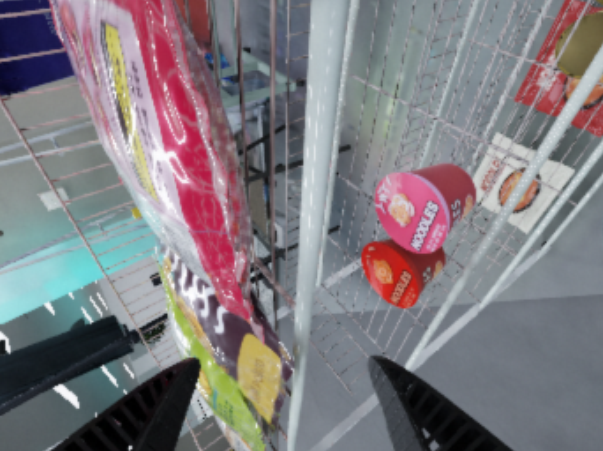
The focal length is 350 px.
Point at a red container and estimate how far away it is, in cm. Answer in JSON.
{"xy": [424, 192], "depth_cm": 34.0}
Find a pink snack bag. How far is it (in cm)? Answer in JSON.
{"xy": [143, 94], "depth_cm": 12.2}
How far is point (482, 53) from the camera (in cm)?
86.7
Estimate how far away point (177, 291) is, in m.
0.290
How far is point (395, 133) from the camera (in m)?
1.195
